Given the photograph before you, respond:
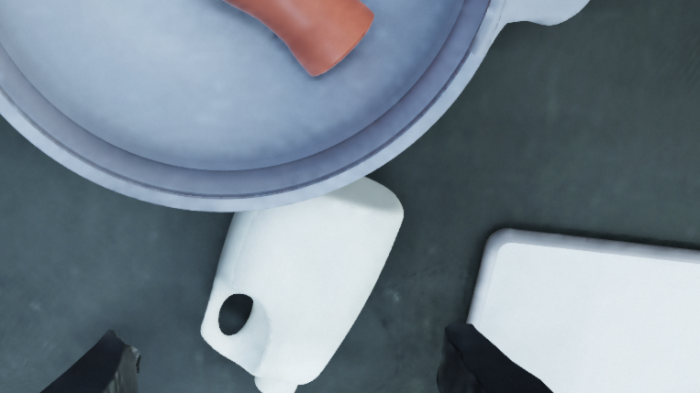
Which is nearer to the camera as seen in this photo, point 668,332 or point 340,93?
point 340,93

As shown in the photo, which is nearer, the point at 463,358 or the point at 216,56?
the point at 463,358

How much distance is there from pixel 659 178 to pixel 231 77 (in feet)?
0.425

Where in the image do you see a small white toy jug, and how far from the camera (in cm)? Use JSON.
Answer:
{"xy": [351, 228], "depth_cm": 22.1}

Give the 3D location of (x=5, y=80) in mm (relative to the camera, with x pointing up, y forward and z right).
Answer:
(25, 178, -74)

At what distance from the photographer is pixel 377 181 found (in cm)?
24.9

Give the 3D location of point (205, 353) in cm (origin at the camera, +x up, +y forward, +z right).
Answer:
(-4.9, 26.2, -4.5)

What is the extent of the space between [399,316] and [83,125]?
0.384 feet

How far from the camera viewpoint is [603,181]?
25.8 centimetres

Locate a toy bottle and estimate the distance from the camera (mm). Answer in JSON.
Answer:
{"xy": [306, 10], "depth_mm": 195}

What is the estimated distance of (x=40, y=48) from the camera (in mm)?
198

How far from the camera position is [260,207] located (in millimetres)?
191

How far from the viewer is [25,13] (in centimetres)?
19.6

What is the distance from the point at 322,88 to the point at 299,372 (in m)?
0.081

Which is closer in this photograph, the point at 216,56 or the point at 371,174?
the point at 216,56

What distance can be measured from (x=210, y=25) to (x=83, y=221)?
0.069 m

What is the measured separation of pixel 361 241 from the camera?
0.734 feet

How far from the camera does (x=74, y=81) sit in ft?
0.665

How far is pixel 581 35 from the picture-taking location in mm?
240
